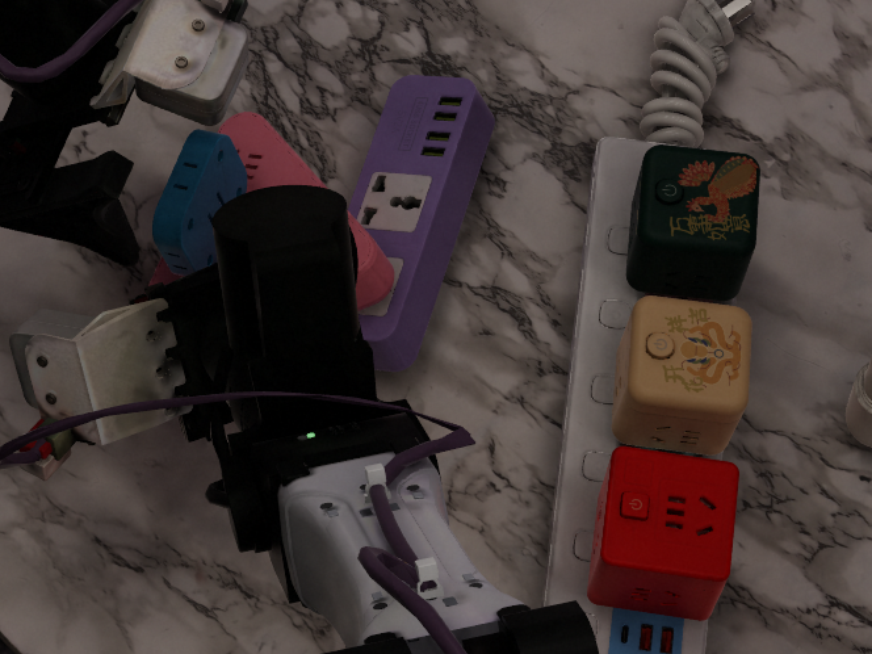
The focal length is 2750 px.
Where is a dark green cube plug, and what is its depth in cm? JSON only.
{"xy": [716, 231], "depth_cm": 134.0}
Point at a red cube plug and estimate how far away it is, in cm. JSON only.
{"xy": [654, 528], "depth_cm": 127.4}
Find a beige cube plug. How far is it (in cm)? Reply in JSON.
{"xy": [666, 352], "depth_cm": 131.1}
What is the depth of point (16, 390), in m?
1.410
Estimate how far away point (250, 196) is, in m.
1.192
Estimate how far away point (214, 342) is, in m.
1.260
